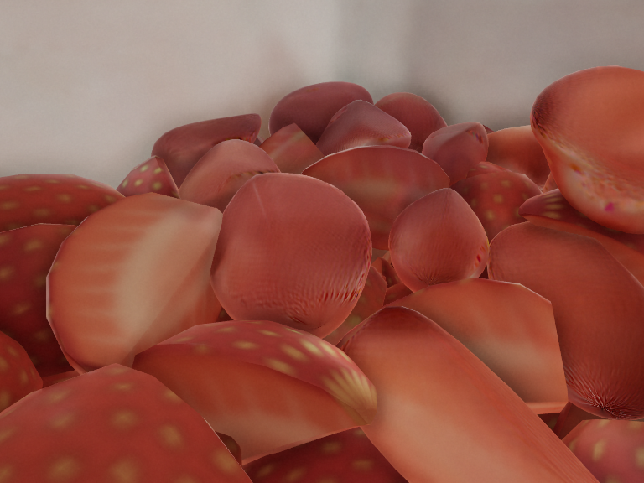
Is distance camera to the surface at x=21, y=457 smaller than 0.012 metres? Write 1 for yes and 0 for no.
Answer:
0
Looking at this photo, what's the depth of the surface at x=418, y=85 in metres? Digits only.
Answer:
0.130
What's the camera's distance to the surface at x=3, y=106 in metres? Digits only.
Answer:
0.071
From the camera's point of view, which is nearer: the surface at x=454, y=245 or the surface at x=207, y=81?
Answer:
surface at x=454, y=245
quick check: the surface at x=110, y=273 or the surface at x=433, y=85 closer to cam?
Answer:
surface at x=110, y=273
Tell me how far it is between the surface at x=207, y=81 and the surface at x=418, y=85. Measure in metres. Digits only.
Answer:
0.066
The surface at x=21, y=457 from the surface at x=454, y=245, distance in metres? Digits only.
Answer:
0.050
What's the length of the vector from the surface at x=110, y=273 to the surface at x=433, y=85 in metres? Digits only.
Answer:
0.110
